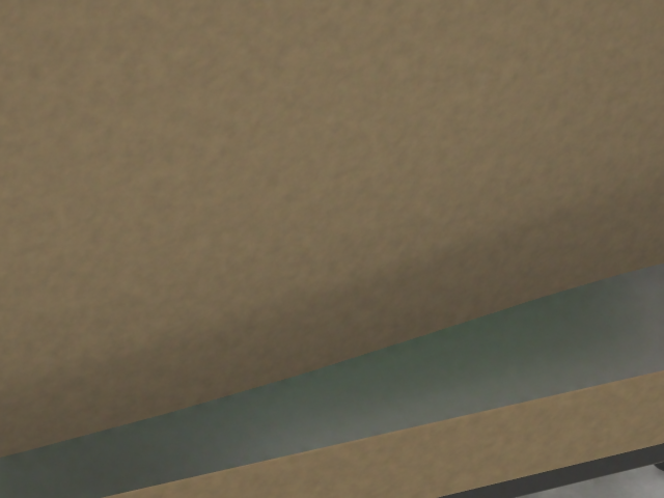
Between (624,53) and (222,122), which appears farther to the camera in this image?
(624,53)

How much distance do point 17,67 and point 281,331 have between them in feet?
0.322

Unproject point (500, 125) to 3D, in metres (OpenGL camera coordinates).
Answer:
(0.034, 0.025, -0.433)

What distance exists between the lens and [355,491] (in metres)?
0.449

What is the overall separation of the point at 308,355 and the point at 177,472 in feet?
0.131

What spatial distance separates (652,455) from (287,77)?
0.173 m

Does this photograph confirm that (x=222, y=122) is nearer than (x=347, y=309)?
Yes

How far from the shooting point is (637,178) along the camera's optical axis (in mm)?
466

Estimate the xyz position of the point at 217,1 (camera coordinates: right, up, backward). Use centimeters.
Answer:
(-2.0, 4.3, -37.5)

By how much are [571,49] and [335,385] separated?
0.084 m

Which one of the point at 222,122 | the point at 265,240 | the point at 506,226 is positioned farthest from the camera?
the point at 506,226

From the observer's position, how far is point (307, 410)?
44.3cm

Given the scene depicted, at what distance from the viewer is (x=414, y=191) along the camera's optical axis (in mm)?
432

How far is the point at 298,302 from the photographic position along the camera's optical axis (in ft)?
1.429

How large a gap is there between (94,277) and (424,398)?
0.082m

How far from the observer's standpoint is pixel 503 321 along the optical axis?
0.470 meters

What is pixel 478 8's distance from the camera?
0.409 metres

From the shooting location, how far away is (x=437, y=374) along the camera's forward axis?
1.492ft

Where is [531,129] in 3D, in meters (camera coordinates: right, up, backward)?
(0.040, 0.024, -0.439)

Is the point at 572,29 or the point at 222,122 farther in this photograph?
the point at 572,29

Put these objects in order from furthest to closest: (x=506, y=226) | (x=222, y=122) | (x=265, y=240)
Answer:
(x=506, y=226), (x=265, y=240), (x=222, y=122)

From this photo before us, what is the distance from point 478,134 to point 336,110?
0.038 meters

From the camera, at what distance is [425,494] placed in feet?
1.505
